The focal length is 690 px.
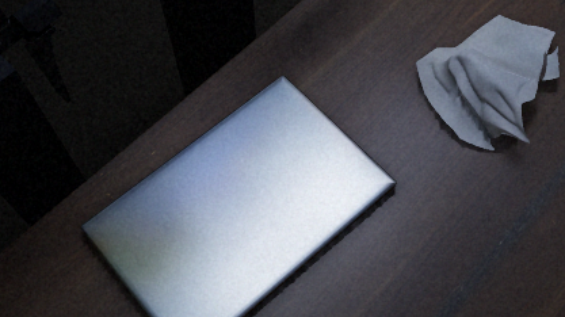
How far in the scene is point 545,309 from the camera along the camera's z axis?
0.878 metres

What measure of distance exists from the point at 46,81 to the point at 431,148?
1.442 m

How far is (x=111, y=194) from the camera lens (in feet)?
3.131

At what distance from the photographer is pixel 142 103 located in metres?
2.029

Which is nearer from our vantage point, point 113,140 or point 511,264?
point 511,264

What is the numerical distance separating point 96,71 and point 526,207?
1.487 metres

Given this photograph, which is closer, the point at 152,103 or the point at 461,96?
the point at 461,96

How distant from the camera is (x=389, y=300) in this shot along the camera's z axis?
0.885 meters

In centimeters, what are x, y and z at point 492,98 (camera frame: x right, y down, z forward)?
(28.5, -8.2, 94.7)

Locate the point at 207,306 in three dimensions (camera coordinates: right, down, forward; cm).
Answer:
(-9.3, 18.4, 86.6)

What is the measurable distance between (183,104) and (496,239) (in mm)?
474

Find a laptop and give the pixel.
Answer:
(240,194)

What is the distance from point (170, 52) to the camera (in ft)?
6.922

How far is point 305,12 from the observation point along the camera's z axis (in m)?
1.088

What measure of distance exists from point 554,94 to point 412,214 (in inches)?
11.43

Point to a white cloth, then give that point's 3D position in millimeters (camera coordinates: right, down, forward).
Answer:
[507,72], at (308, -118, 954)

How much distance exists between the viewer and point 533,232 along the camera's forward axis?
923 millimetres

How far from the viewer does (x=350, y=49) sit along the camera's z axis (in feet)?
3.465

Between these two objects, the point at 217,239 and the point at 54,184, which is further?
the point at 54,184
